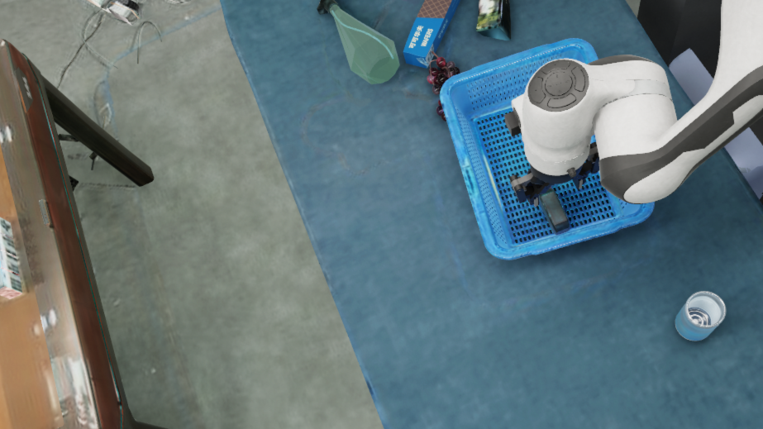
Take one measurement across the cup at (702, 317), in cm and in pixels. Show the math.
True size ~ 5.7 cm
Edge pixels: (686, 301), (714, 329)
Size in the image = sqrt((714 - 686)**2 + (329 - 301)**2) = 40 px
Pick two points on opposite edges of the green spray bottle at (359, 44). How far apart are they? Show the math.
True size ~ 7.6 cm
Edge pixels: (348, 62), (370, 28)
Size in the image = sqrt((370 - 348)**2 + (62 - 28)**2) = 40 px
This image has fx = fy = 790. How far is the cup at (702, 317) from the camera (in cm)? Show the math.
Distance from the camera = focal length * true size / size in the image = 790 * 5.7 / 40 = 112.6 cm
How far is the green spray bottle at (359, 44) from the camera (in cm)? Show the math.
Distance from the camera = focal length * true size / size in the image = 790 * 7.6 / 40 = 150.1 cm
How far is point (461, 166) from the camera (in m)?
1.31
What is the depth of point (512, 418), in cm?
125.3
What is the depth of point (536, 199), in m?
1.22
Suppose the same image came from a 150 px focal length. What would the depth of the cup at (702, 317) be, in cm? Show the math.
Distance from the camera = focal length * true size / size in the image = 150 * 5.7 / 40 = 21.4 cm
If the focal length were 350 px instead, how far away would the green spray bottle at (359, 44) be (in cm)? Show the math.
Distance from the camera = focal length * true size / size in the image = 350 * 7.6 / 40 = 66.5 cm
